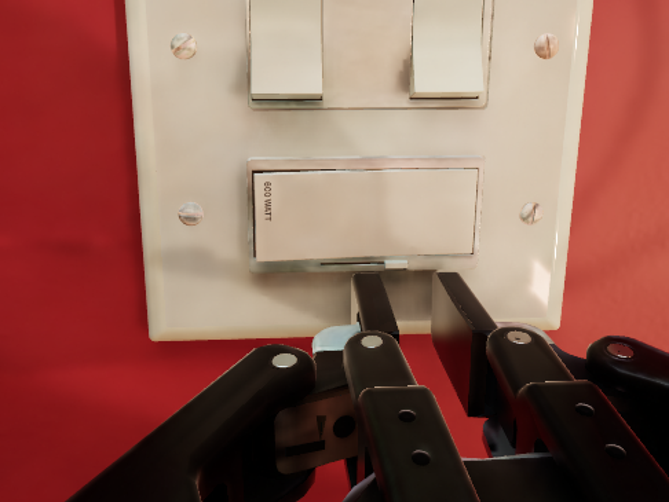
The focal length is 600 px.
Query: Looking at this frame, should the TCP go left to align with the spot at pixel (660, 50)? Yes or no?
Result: no
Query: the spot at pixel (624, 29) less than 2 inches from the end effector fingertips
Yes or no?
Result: no
